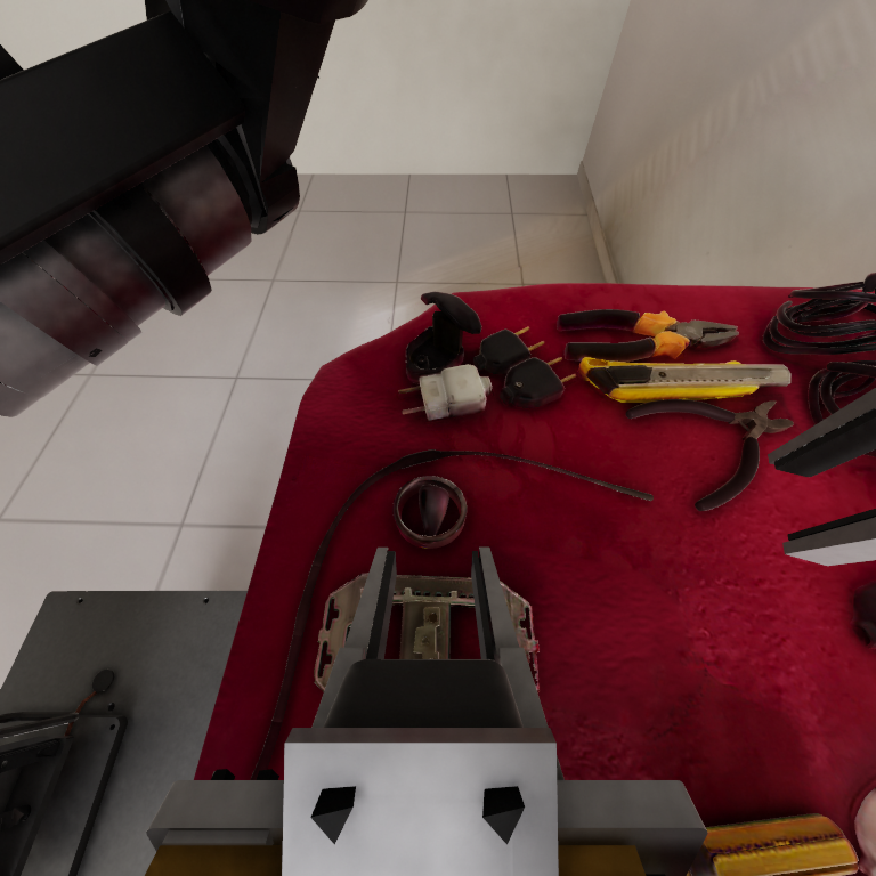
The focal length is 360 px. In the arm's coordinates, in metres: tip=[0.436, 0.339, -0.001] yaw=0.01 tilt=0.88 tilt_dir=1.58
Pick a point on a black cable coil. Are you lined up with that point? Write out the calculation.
Black cable coil: at (820, 301)
Spot straight below the gripper: (435, 587)
Error right in the picture ≈ 0.329 m
Error up in the picture ≈ 0.225 m
Picture right, in the arm's axes = (cos(yaw), sin(yaw)) = (cos(0.01), sin(0.01)) = (1.000, 0.010)
Picture up, in the arm's axes = (-sin(yaw), cos(yaw)) = (-0.010, 1.000)
Move = error right × picture right + error up × picture up = 0.329 × (1.000, 0.010) + 0.225 × (-0.010, 1.000) = (0.327, 0.228) m
Target = tip + move = (0.436, 0.339) + (0.327, 0.228) = (0.763, 0.567) m
Length of the move = √(0.327² + 0.228²) = 0.399 m
Lined up (within 0.02 m)? 0.399 ≥ 0.02, so no
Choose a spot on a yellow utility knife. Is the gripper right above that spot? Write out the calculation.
Yellow utility knife: at (713, 382)
Spot straight below the gripper: (435, 587)
Error right in the picture ≈ 0.203 m
Error up in the picture ≈ 0.137 m
Picture right, in the arm's axes = (cos(yaw), sin(yaw)) = (cos(0.01), sin(0.01)) = (1.000, 0.010)
Picture up, in the arm's axes = (-sin(yaw), cos(yaw)) = (-0.010, 1.000)
Move = error right × picture right + error up × picture up = 0.203 × (1.000, 0.010) + 0.137 × (-0.010, 1.000) = (0.202, 0.139) m
Target = tip + move = (0.436, 0.339) + (0.202, 0.139) = (0.638, 0.478) m
Length of the move = √(0.202² + 0.139²) = 0.245 m
Lined up (within 0.02 m)? 0.245 ≥ 0.02, so no
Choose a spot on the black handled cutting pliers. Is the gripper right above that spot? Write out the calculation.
Black handled cutting pliers: at (759, 419)
Spot straight below the gripper: (435, 587)
Error right in the picture ≈ 0.233 m
Error up in the picture ≈ 0.112 m
Picture right, in the arm's axes = (cos(yaw), sin(yaw)) = (cos(0.01), sin(0.01)) = (1.000, 0.010)
Picture up, in the arm's axes = (-sin(yaw), cos(yaw)) = (-0.010, 1.000)
Move = error right × picture right + error up × picture up = 0.233 × (1.000, 0.010) + 0.112 × (-0.010, 1.000) = (0.232, 0.114) m
Target = tip + move = (0.436, 0.339) + (0.232, 0.114) = (0.668, 0.453) m
Length of the move = √(0.232² + 0.114²) = 0.258 m
Lined up (within 0.02 m)? 0.258 ≥ 0.02, so no
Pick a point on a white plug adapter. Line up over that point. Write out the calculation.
White plug adapter: at (454, 386)
Spot straight below the gripper: (435, 587)
Error right in the picture ≈ 0.014 m
Error up in the picture ≈ 0.134 m
Picture right, in the arm's axes = (cos(yaw), sin(yaw)) = (cos(0.01), sin(0.01)) = (1.000, 0.010)
Picture up, in the arm's axes = (-sin(yaw), cos(yaw)) = (-0.010, 1.000)
Move = error right × picture right + error up × picture up = 0.014 × (1.000, 0.010) + 0.134 × (-0.010, 1.000) = (0.013, 0.134) m
Target = tip + move = (0.436, 0.339) + (0.013, 0.134) = (0.449, 0.473) m
Length of the move = √(0.013² + 0.134²) = 0.135 m
Lined up to begin with (within 0.02 m)? 0.135 ≥ 0.02, so no
